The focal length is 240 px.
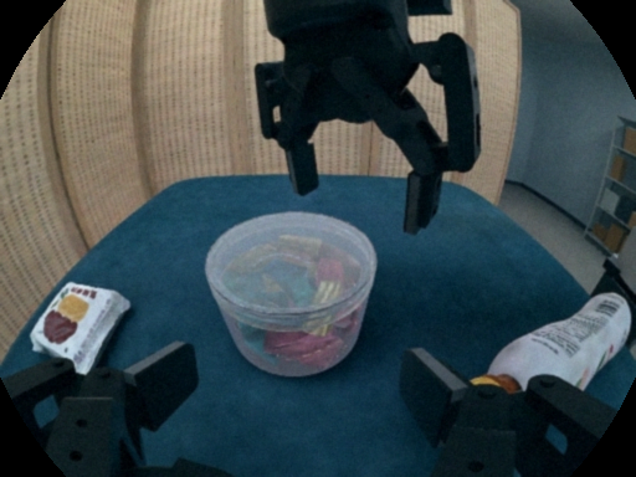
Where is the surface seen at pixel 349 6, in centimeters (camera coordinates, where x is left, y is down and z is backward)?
(-1.3, -9.2, -6.2)

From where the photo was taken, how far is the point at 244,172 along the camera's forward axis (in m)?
0.894

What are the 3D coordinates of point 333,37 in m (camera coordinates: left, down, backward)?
(-0.008, -0.099, -0.089)

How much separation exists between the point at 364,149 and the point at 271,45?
1.753 feet

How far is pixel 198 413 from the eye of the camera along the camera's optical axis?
4.08 inches

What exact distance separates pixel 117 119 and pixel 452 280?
3.355 feet

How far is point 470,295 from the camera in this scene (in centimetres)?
19.2

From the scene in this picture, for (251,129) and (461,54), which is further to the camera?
(251,129)

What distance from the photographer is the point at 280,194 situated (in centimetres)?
39.5

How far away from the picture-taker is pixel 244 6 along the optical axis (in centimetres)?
54.2

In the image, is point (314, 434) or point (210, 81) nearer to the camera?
point (314, 434)

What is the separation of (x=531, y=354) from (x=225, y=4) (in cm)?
110.3

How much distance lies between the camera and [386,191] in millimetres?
416

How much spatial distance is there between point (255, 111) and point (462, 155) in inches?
34.26

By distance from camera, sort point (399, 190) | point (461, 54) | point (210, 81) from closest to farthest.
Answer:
point (461, 54) → point (399, 190) → point (210, 81)

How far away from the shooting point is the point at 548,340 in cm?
7.8

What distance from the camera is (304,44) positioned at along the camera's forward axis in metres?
0.101
